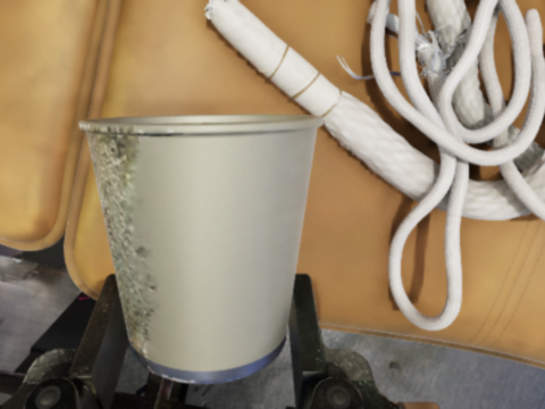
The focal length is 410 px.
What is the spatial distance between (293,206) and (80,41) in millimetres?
117

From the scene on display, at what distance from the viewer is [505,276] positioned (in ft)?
0.75

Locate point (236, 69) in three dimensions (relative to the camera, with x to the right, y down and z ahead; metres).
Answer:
(-0.015, -0.056, 0.168)

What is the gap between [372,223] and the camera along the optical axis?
0.678 ft

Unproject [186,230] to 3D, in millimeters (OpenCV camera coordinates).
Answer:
(-20, 6, 95)

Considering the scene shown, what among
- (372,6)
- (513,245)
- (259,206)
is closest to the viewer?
(259,206)

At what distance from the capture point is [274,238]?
0.342 feet

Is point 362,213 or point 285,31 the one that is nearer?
point 285,31

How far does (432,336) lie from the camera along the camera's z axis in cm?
24.2

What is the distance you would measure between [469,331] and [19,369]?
45.9cm

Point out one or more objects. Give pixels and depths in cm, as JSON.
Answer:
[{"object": "grey cup", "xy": [177, 248], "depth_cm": 9.7}, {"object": "tangled white cord", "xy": [457, 174], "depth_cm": 18.6}, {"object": "thick white rope", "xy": [270, 61], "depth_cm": 15.9}]

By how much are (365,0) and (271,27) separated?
0.148 ft

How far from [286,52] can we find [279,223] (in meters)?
0.09

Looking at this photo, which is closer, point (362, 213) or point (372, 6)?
point (372, 6)

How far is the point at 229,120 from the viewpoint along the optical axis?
152mm

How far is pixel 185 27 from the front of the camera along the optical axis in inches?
6.25

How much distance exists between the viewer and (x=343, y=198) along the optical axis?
0.654 ft

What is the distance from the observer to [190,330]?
0.10 m
